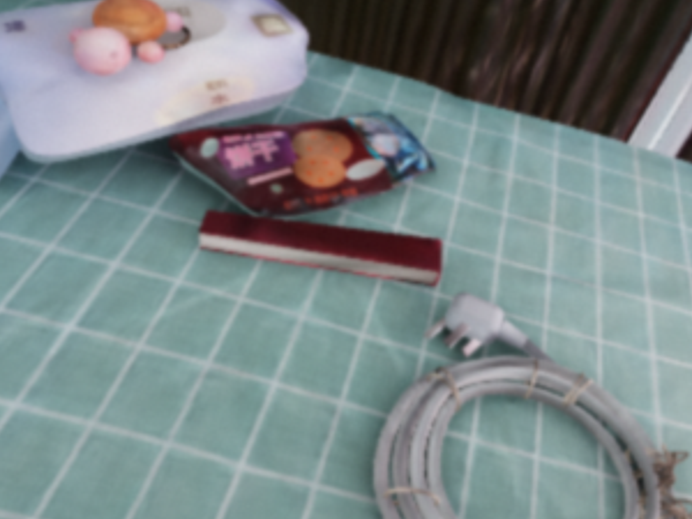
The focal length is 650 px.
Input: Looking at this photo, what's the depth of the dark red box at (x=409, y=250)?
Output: The camera is separated from the dark red box at (x=409, y=250) by 44.0 centimetres.
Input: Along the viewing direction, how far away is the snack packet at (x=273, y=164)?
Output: The camera sees the snack packet at (x=273, y=164) at a depth of 46.2 centimetres.
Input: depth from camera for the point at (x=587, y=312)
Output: The camera sees the point at (x=587, y=312) at a depth of 44.5 centimetres.
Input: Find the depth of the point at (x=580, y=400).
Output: The depth of the point at (x=580, y=400) is 38.1 centimetres.
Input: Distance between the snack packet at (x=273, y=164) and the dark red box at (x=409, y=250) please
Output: The straight-line distance between the snack packet at (x=273, y=164) and the dark red box at (x=409, y=250) is 11.2 centimetres.
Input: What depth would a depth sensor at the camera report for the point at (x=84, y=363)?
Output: Measured from the camera, the point at (x=84, y=363) is 38.5 centimetres away.
